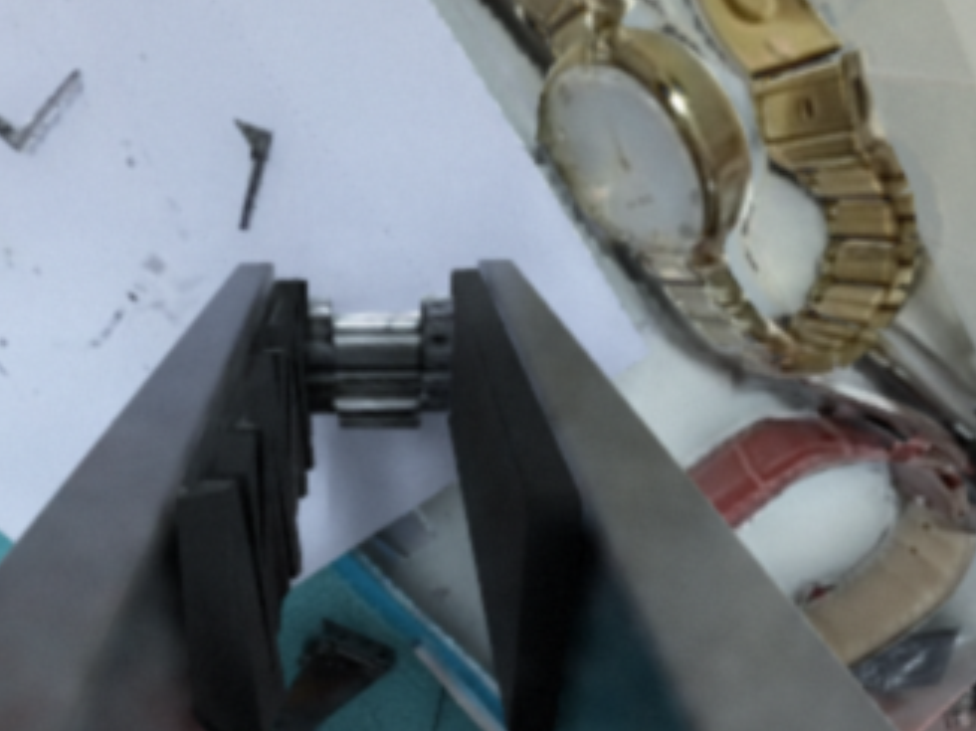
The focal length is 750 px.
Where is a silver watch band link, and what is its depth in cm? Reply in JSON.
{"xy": [353, 350], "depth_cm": 8.2}
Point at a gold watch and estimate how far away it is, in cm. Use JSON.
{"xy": [628, 147], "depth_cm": 10.5}
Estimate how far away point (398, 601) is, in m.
0.162
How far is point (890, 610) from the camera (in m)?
0.159
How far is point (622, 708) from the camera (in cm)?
3.4
